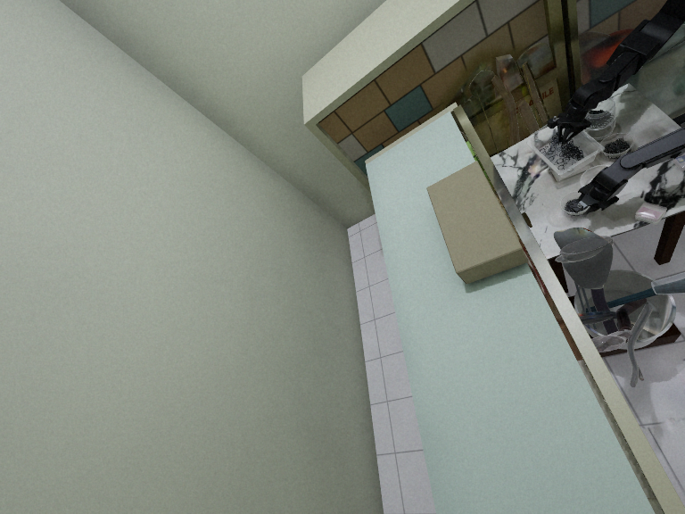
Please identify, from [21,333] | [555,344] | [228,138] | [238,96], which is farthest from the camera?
[228,138]

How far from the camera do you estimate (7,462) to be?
753mm

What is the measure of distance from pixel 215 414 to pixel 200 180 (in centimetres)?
116.0

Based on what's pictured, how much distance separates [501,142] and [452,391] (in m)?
1.333

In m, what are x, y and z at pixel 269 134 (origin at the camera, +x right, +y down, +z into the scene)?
(-0.489, -0.825, 2.044)

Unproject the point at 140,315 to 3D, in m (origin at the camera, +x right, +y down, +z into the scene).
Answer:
(-0.754, 0.218, 1.135)

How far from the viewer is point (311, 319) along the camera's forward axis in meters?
1.950

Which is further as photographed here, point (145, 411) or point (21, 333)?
point (145, 411)

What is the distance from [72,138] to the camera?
119.2 centimetres

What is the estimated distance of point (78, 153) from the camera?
118.6 centimetres

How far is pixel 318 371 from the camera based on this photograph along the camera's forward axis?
1.809 meters

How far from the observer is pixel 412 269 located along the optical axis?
1071 millimetres

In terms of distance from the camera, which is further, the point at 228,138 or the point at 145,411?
the point at 228,138

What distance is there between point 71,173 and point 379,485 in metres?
2.216

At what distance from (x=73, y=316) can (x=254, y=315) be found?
73.9 centimetres

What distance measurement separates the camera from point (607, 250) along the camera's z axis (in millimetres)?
967

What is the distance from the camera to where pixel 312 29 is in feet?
5.155
